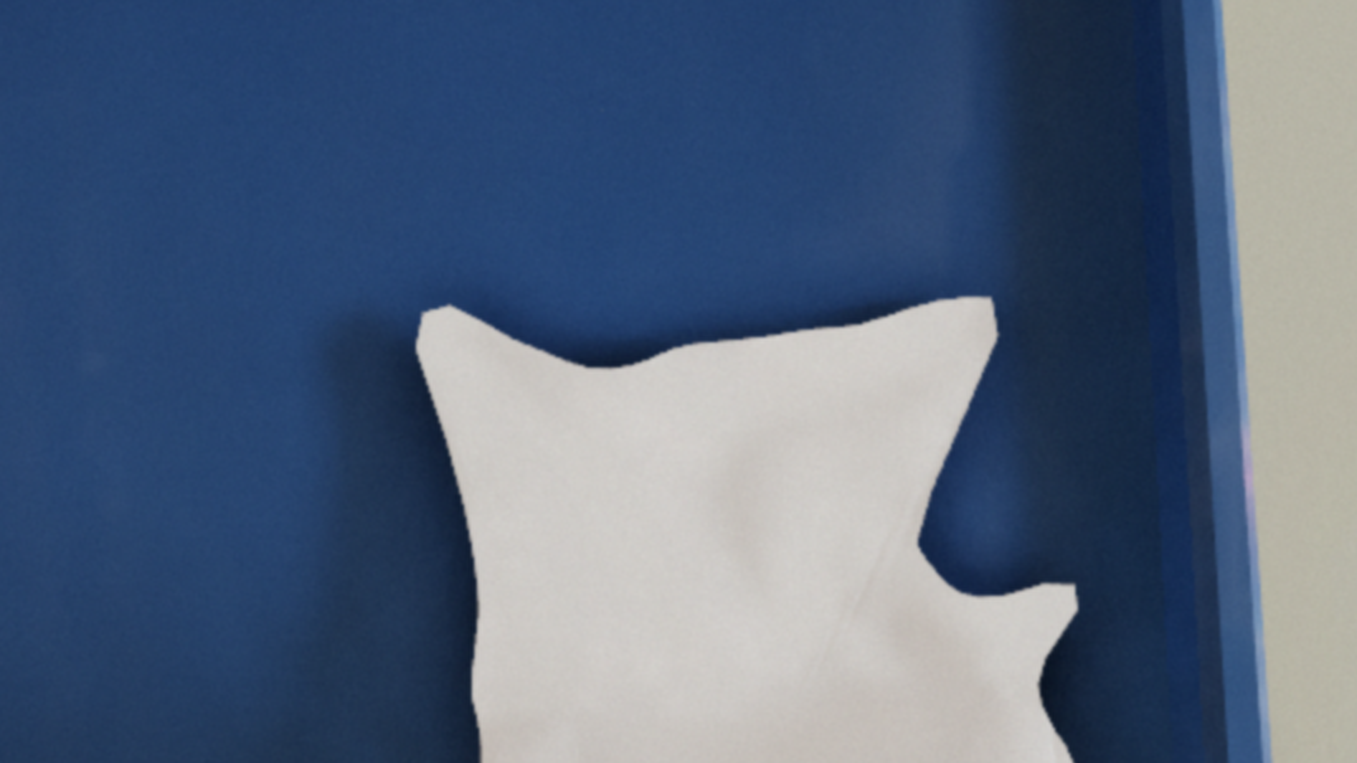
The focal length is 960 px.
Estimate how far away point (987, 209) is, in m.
0.133
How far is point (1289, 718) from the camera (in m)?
0.597
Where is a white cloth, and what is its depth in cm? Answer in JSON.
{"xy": [698, 591], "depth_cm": 11.6}
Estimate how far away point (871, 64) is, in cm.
13.6
